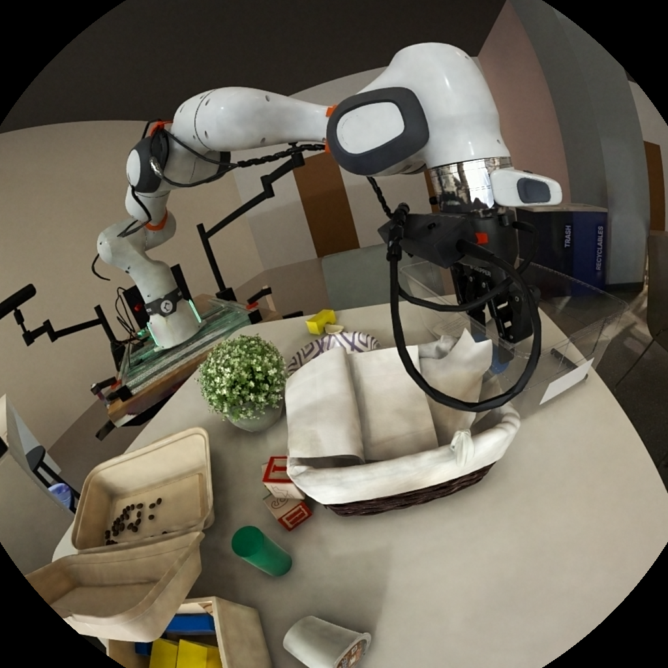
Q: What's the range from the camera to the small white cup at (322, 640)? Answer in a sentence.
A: The small white cup at (322, 640) sits 9.1 cm from the camera.
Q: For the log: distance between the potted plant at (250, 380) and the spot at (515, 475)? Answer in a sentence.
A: Measured in 3D, the distance from the potted plant at (250, 380) to the spot at (515, 475) is 30.0 cm.
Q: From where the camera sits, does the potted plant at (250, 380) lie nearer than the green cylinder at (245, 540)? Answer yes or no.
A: no
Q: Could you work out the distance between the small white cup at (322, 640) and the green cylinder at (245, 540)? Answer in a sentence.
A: The vector from the small white cup at (322, 640) to the green cylinder at (245, 540) has a length of 9.6 cm.
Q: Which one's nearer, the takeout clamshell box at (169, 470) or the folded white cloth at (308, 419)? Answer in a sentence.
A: The takeout clamshell box at (169, 470) and the folded white cloth at (308, 419) differ in depth, and the closer of them is the folded white cloth.
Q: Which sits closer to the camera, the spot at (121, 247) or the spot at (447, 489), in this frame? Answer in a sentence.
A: In the comparison between the spot at (121, 247) and the spot at (447, 489), the closer to the camera is the spot at (447, 489).
